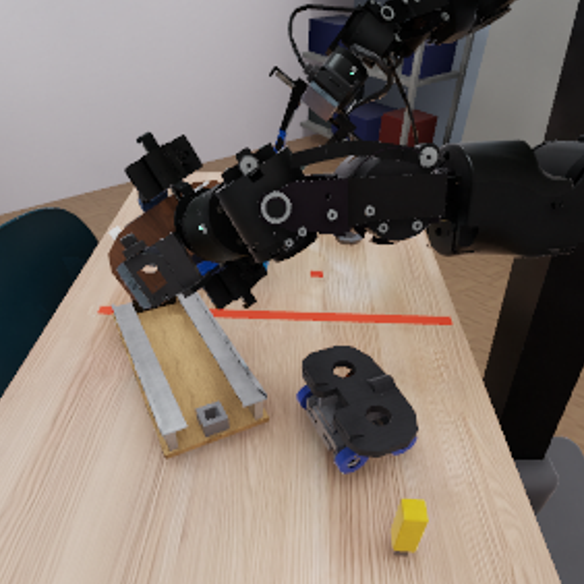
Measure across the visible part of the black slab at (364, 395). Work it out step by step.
Real size ≈ 9.5 cm
Edges: (314, 426), (393, 379)
Size in pixels = √((393 - 314)² + (426 - 379)²) = 92 px
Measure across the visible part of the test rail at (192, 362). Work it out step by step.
Real size ≈ 12.5 cm
Edges: (136, 383), (233, 347)
Size in pixels = √((233 - 136)² + (383 - 347)²) = 103 px
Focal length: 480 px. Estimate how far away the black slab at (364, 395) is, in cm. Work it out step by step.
Depth = focal length · real size / size in pixels = 480 · 9.5 / 92 = 49.6 cm
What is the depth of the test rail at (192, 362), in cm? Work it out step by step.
Depth = focal length · real size / size in pixels = 480 · 12.5 / 103 = 58.3 cm
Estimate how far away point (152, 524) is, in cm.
44.9
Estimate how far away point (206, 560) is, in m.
0.42
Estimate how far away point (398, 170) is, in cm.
29.6
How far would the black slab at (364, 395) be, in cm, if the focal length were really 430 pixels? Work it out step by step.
Depth = focal length · real size / size in pixels = 430 · 9.5 / 92 = 44.4 cm
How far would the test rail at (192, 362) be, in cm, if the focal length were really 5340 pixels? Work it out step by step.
Depth = focal length · real size / size in pixels = 5340 · 12.5 / 103 = 648.1 cm
